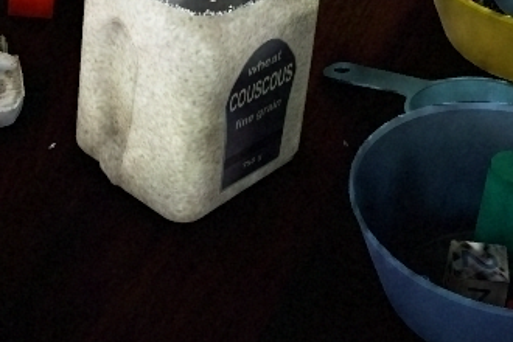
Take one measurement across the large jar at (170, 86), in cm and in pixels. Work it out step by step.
Actual span: about 12.7 cm
Edges: (79, 76), (304, 103)
Span in pixels = sqrt((304 - 79)^2 + (103 - 76)^2) = 227 px
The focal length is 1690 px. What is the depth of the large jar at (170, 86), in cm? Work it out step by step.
Distance from the camera = focal length * actual span / span in pixels = 1690 * 12.7 / 227 = 94.6 cm
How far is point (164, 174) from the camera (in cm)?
91.1
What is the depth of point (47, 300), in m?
0.861
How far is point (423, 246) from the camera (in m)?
0.937
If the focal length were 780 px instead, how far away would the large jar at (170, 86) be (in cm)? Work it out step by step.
Distance from the camera = focal length * actual span / span in pixels = 780 * 12.7 / 227 = 43.6 cm
